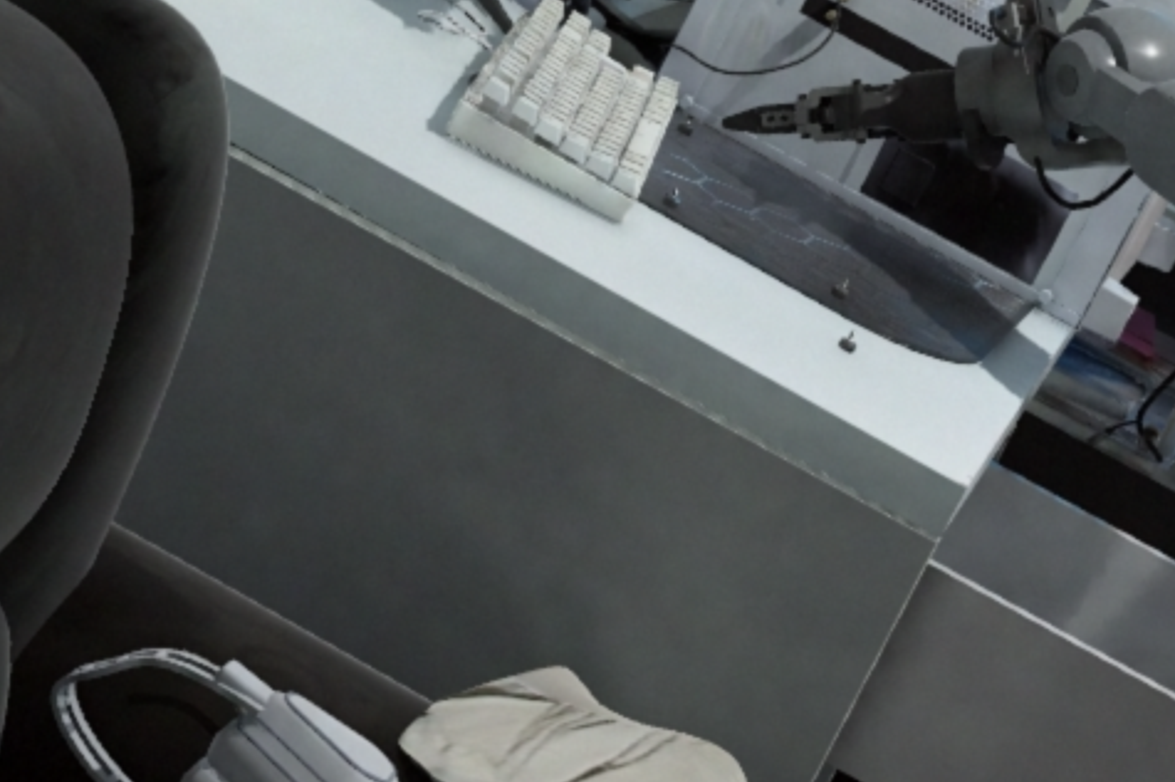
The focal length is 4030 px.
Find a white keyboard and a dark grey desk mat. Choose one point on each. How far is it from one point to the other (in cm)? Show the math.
White keyboard: pixel (572, 127), depth ~ 254.4 cm
Dark grey desk mat: pixel (886, 288), depth ~ 269.5 cm
Gap across the image ~ 23.2 cm
Depth gap = 269.5 - 254.4 = 15.1 cm
Straight-line distance = sqrt(gap across the image**2 + depth gap**2) = sqrt(23.2**2 + 15.1**2) = 27.7 cm
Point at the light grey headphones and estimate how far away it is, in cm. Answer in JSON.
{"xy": [275, 765], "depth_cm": 201.1}
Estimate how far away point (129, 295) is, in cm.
202.1
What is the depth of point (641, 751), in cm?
220.5
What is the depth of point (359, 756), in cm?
202.9
